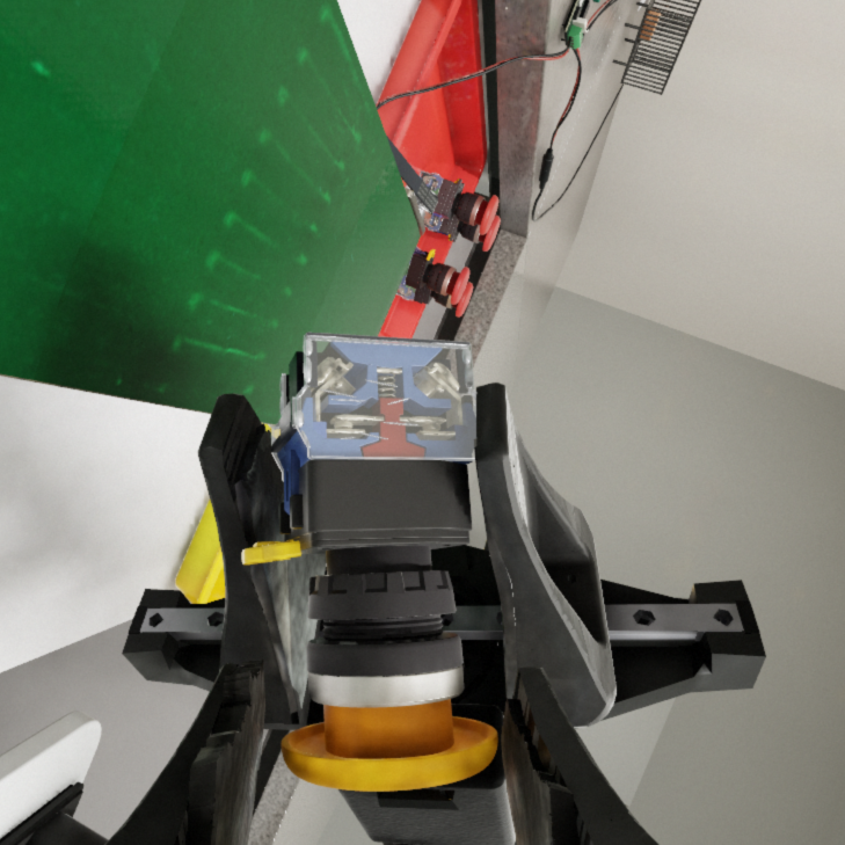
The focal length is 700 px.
Project the fingertip-to-conveyor at (420, 206) vector onto the approach axis: how long is it in millimetres?
369
Gripper needs to face the conveyor at (420, 206). What's the shift across and up/down in millimetres? Positive means right and up.
29, 19
